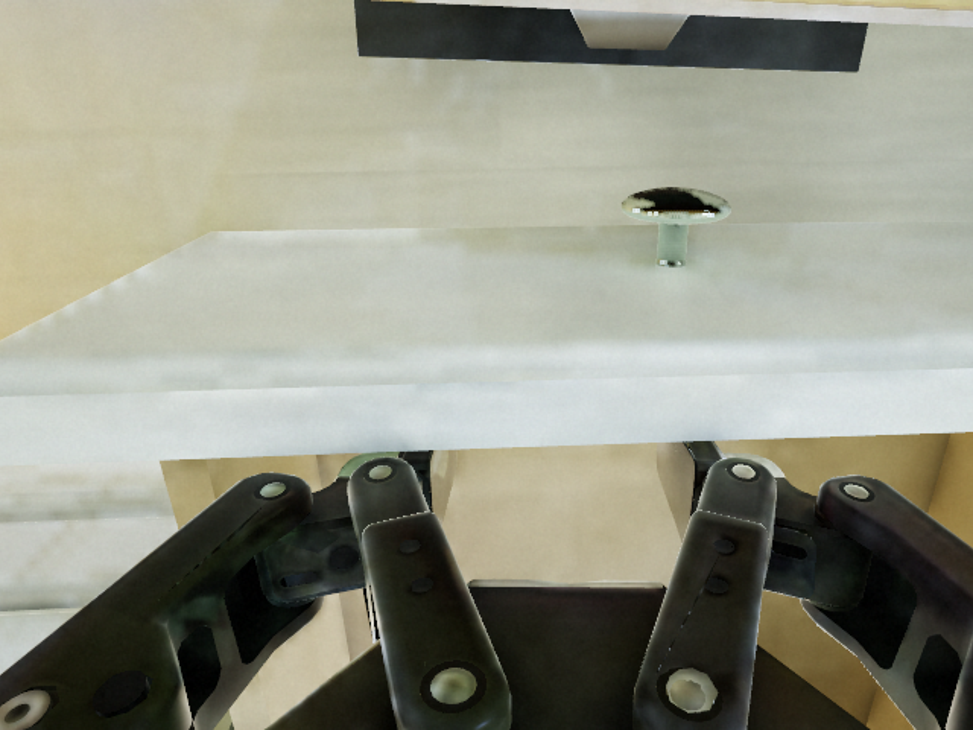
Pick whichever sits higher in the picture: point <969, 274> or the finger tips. Point <969, 274> is higher in the picture.
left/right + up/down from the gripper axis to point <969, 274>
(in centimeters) Shift 11.6 cm right and 3.4 cm up.
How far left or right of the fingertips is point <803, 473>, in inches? Looks like 4.2 in right.
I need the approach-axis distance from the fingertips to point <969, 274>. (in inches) Something like 1.0 in.
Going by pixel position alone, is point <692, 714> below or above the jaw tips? Point <692, 714> appears below the jaw tips in the frame.
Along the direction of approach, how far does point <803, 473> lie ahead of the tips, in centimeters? It's 8.1 cm.
